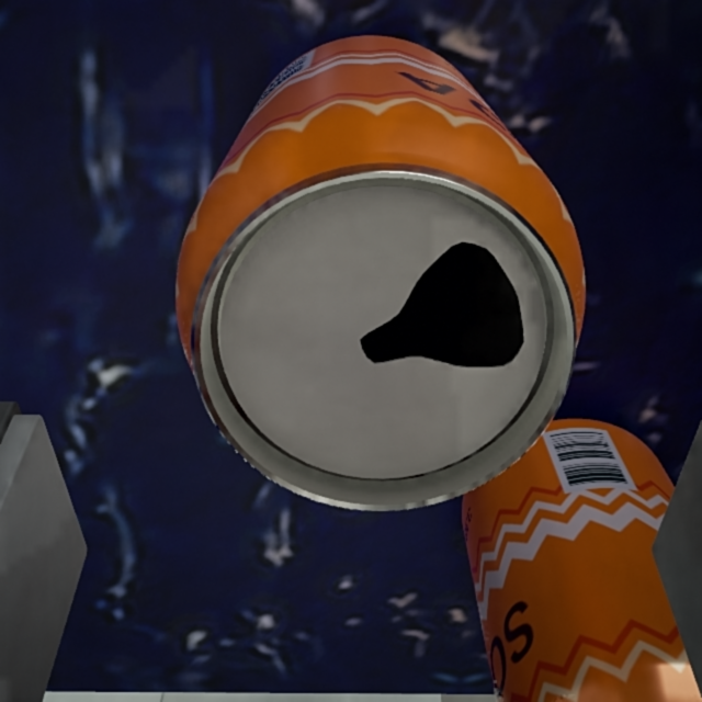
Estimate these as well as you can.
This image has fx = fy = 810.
* **the orange drink can at [396, 263] depth from viewpoint (m):** 0.114
* **pixel [13, 533] camera depth (m):** 0.087
* **pixel [281, 240] to pixel [528, 204] straight line (m):** 0.035
* **depth at pixel [451, 171] (m):** 0.109
* **pixel [252, 202] depth value (m):** 0.113
* **pixel [281, 240] range from camera (m):** 0.112
